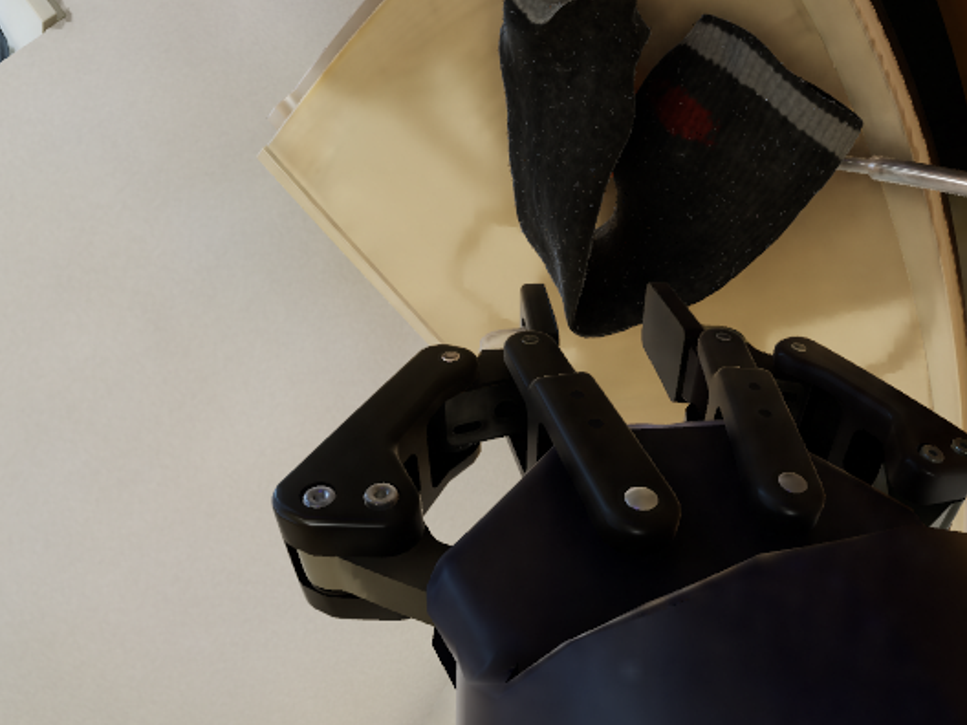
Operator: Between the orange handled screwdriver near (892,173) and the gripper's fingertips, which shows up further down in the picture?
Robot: The gripper's fingertips.
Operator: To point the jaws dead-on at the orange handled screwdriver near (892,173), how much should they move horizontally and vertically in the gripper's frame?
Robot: 11.7 cm right, then 5.2 cm up.
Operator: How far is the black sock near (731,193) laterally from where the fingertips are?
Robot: 5.7 cm right.
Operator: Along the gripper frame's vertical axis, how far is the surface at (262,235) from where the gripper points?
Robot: 6.6 cm down.
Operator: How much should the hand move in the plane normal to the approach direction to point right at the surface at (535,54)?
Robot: 1.5 cm left, then 7.9 cm up.
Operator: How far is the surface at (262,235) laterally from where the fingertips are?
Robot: 24.4 cm left.
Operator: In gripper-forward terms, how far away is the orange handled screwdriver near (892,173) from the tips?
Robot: 1.4 cm.
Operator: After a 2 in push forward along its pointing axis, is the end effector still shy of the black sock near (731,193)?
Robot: No.
